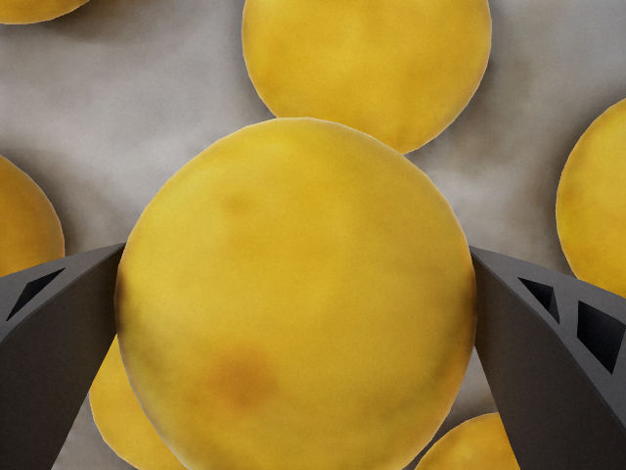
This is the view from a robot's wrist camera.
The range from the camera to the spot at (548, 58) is 213 mm.
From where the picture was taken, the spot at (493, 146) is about 215 mm away.
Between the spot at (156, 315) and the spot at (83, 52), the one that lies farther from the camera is the spot at (83, 52).
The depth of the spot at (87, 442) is 222 mm.
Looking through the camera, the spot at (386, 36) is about 169 mm away.
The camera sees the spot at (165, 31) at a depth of 214 mm.
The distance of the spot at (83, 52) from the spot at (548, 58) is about 153 mm.
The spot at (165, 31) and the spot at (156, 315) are 139 mm apart.
